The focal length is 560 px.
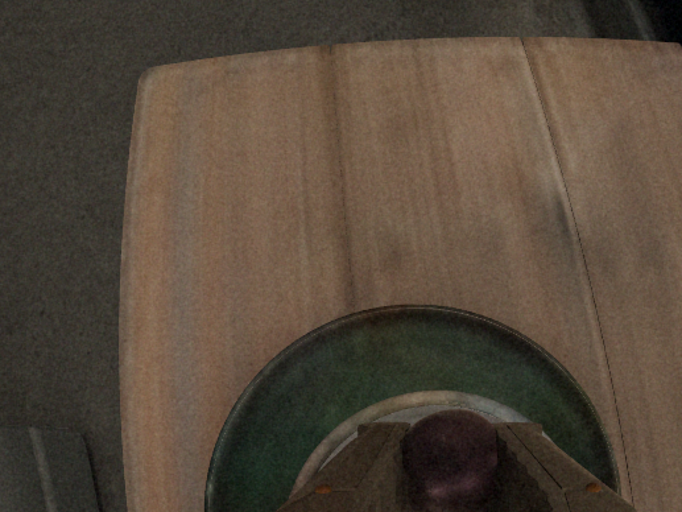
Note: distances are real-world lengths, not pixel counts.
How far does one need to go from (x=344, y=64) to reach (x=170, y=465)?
0.958 ft

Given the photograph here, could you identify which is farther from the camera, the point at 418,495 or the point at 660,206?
the point at 660,206

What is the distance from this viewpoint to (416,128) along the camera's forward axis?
372 millimetres

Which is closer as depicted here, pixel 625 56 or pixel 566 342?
pixel 566 342

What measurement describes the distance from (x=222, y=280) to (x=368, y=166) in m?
0.118

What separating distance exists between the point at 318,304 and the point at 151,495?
0.499 feet

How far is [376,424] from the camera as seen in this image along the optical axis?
0.135m

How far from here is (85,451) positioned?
704 millimetres

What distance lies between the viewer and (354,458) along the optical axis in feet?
0.385

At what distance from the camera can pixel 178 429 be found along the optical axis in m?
0.310

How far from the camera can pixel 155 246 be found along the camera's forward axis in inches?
13.78

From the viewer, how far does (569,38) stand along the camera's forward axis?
39.8 centimetres

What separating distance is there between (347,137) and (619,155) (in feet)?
0.630

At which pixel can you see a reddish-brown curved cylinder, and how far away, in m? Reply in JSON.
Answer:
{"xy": [453, 467], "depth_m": 0.116}

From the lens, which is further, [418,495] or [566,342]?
[566,342]

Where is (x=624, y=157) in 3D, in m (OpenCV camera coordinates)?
(0.199, -0.071, 0.359)

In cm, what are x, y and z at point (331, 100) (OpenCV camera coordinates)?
(-0.8, -10.7, 38.2)

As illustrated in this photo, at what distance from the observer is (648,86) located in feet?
1.251
